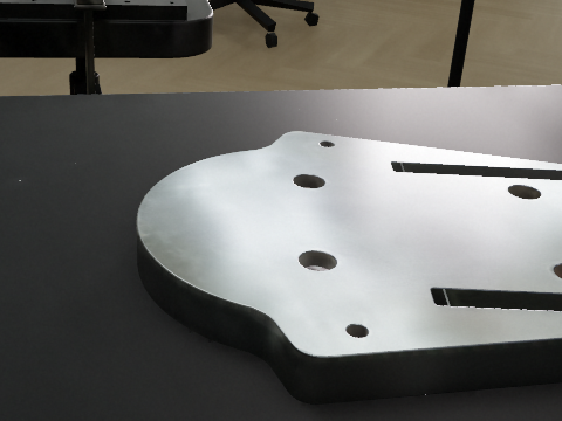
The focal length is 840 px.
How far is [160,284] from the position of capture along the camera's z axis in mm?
319

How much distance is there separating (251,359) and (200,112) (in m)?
0.238

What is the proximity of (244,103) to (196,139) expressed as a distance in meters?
0.066

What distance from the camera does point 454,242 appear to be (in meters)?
0.344

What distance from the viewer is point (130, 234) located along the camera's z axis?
37.3 cm

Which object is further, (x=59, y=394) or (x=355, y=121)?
(x=355, y=121)

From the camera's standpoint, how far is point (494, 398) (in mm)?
290

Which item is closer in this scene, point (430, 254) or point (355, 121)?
point (430, 254)

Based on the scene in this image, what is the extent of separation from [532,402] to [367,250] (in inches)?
3.35

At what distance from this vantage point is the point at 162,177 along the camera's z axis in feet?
1.398

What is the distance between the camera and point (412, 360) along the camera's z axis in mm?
280

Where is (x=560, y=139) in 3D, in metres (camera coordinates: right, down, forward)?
(0.168, -0.043, 0.505)

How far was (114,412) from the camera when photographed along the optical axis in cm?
27.2

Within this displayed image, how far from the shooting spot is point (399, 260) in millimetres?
328

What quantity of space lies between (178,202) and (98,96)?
188 millimetres

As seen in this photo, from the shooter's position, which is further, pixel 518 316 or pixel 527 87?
pixel 527 87

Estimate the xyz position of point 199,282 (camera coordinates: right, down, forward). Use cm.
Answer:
(-3.0, 2.6, 30.6)
